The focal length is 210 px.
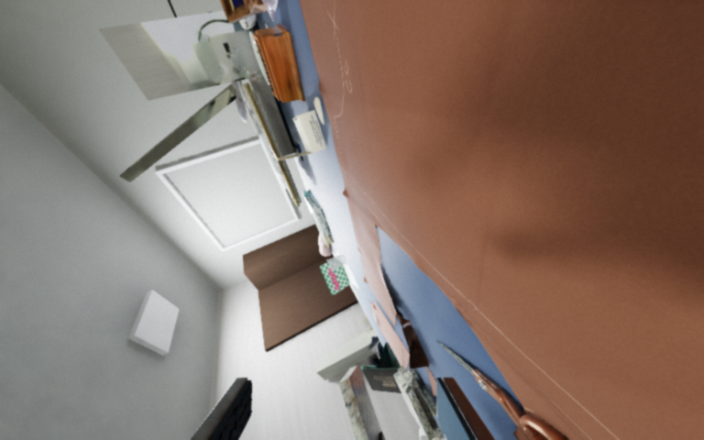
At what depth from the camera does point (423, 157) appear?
0.693 ft

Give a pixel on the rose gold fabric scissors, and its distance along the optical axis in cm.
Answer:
(540, 426), 20.3 cm

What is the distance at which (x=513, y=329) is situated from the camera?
0.635 ft

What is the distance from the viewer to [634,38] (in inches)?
3.04

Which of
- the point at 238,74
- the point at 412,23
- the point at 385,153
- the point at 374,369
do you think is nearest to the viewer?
the point at 412,23

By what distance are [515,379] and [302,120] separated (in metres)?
0.574

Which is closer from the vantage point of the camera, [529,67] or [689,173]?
[689,173]

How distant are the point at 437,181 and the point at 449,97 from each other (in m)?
0.075

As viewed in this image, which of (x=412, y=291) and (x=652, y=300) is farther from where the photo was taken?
(x=412, y=291)

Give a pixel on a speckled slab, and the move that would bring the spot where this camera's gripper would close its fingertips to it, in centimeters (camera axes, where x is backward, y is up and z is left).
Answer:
(403,385), offset (-51.2, -39.9, -15.7)

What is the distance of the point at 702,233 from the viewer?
8.1 cm

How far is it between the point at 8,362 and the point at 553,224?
2086 mm

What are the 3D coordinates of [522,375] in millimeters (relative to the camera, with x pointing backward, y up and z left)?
(-208, -154, -169)

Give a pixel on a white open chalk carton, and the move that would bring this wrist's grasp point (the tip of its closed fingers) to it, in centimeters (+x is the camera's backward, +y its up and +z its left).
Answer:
(303, 121), offset (-39.6, 32.8, 11.2)

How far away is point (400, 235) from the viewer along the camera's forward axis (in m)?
0.343

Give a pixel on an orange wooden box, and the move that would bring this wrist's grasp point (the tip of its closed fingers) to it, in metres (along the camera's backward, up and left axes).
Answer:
(282, 58), offset (-0.358, 0.451, 0.150)

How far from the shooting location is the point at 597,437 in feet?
0.523

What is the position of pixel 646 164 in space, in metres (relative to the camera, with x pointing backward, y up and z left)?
(-0.086, 0.023, -0.122)

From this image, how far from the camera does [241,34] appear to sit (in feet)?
2.463

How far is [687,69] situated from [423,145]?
14.3 centimetres

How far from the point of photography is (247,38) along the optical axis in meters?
0.763
